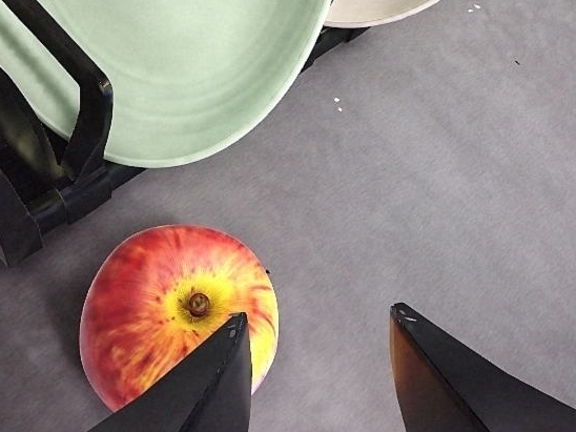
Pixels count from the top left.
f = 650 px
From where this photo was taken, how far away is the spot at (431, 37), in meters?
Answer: Approx. 0.383 meters
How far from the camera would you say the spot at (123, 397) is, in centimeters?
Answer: Approx. 20.9 centimeters
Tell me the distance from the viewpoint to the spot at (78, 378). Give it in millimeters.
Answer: Approx. 255 millimeters
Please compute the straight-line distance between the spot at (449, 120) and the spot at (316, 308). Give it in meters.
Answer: Approx. 0.139 meters
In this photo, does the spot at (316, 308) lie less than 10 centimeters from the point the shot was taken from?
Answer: No
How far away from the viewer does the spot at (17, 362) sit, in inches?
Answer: Approx. 9.9 inches
